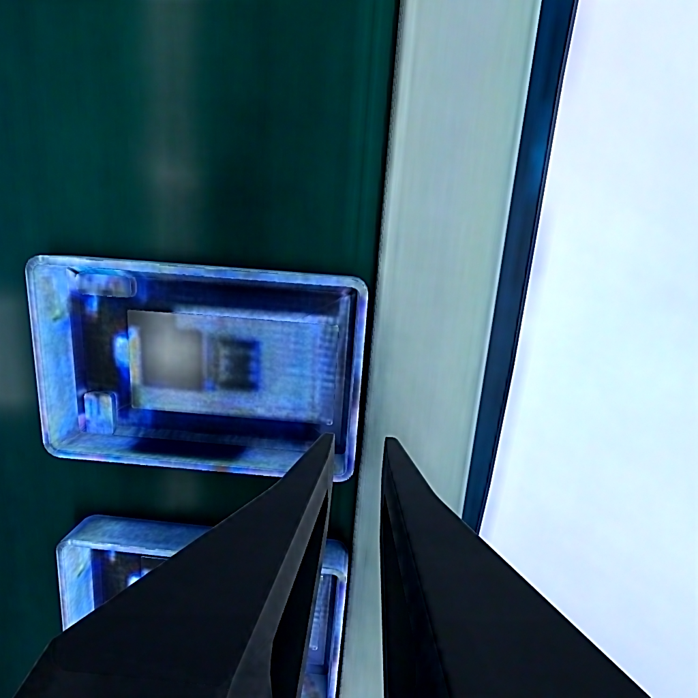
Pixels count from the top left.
camera to the spot at [353, 522] distance pls Answer: 17.2 cm
Estimate the distance from the camera to the spot at [189, 347]. Answer: 15.5 cm
Please report the distance between the lens and the spot at [501, 412]. Answer: 15.4 cm
Are the camera and the spot at [690, 559] separated by more than 40 cm? Answer yes or no. Answer: no
From the camera, how far is the spot at [0, 478]? Answer: 17.5 cm
Where along the depth axis is the spot at [375, 587], counting from the camera? Answer: 16.7 cm
What's the 3D distance the spot at [189, 347] to the spot at [501, 412]? Answer: 11.9 cm
Report the depth value at the spot at [348, 518]. Answer: 17.1 cm
